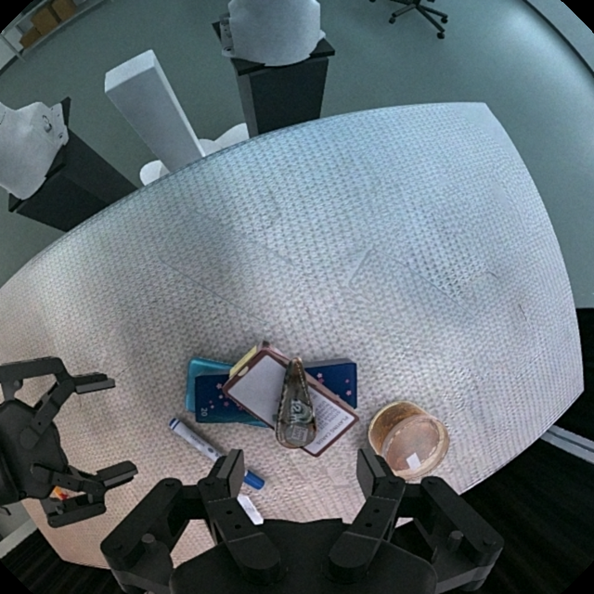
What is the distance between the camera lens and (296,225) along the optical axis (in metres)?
0.32

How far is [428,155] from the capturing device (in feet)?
1.07

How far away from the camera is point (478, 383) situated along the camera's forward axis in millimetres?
310

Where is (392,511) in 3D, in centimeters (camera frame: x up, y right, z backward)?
(-8.0, 3.5, -7.5)

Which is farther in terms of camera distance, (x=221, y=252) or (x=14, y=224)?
(x=14, y=224)

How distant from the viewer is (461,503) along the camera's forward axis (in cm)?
7.5

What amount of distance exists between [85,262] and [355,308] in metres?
0.37

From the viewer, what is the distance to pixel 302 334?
12.12 inches

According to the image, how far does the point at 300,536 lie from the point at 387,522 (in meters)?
0.03

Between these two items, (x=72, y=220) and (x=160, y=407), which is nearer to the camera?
(x=160, y=407)

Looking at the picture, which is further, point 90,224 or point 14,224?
point 14,224

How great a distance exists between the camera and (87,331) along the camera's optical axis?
30.0 centimetres

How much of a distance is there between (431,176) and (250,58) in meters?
0.34

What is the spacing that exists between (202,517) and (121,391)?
27.8cm

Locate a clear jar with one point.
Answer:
(378, 427)

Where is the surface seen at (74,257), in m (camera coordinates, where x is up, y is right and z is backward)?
(0.058, -0.325, -0.305)

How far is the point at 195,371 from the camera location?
0.963 feet

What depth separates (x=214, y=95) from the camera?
102.8 centimetres
